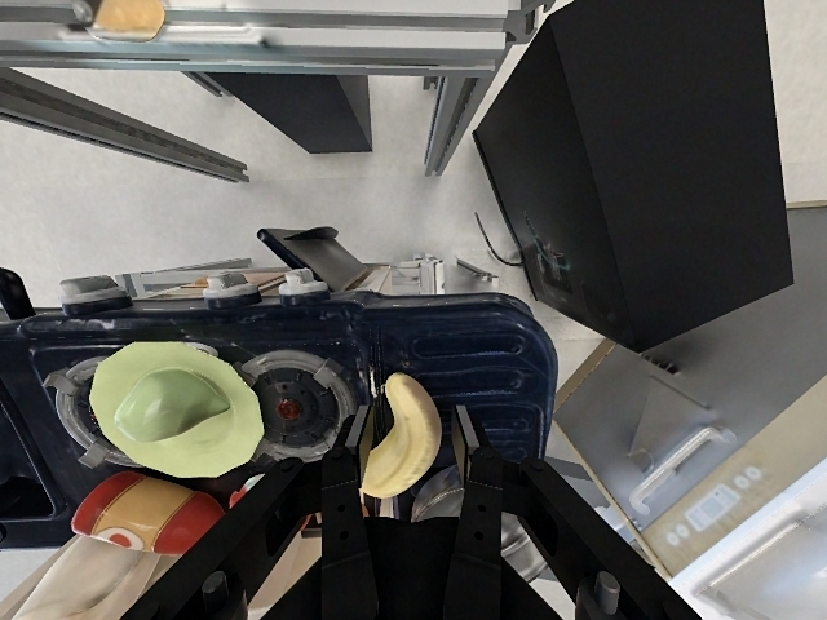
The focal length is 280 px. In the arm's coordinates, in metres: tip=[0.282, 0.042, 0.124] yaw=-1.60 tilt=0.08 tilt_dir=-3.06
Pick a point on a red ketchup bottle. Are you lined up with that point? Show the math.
Red ketchup bottle: pixel (147, 509)
Where the gripper would land: (412, 398)
Offset right in the picture ≈ -0.169 m
Offset up in the picture ≈ -0.064 m
Picture right, in the arm's axes = (cos(yaw), sin(yaw)) = (cos(-1.60), sin(-1.60)) = (-0.029, -1.000)
Picture up, in the arm's axes = (-sin(yaw), cos(yaw)) = (1.000, -0.029)
Move = offset right × picture right + offset up × picture up = -0.169 × (-0.029, -1.000) + (-0.064) × (1.000, -0.029) = (-0.059, 0.171) m
Goal = tip + move = (0.282, 0.042) + (-0.059, 0.171) = (0.223, 0.213) m
Distance to move = √((-0.059)² + 0.171²) = 0.181 m
Lined up (within 0.02 m)? 0.181 ≥ 0.02, so no
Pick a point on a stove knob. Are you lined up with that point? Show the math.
Stove knob: pixel (78, 287)
Where the gripper would land: (412, 398)
Offset right in the picture ≈ -0.203 m
Offset up in the picture ≈ 0.073 m
Picture right, in the arm's axes = (cos(yaw), sin(yaw)) = (cos(-1.60), sin(-1.60)) = (-0.029, -1.000)
Picture up, in the arm's axes = (-sin(yaw), cos(yaw)) = (1.000, -0.029)
Move = offset right × picture right + offset up × picture up = -0.203 × (-0.029, -1.000) + 0.073 × (1.000, -0.029) = (0.079, 0.201) m
Goal = tip + move = (0.282, 0.042) + (0.079, 0.201) = (0.361, 0.243) m
Distance to move = √(0.079² + 0.201²) = 0.216 m
Lined up (within 0.02 m)? 0.216 ≥ 0.02, so no
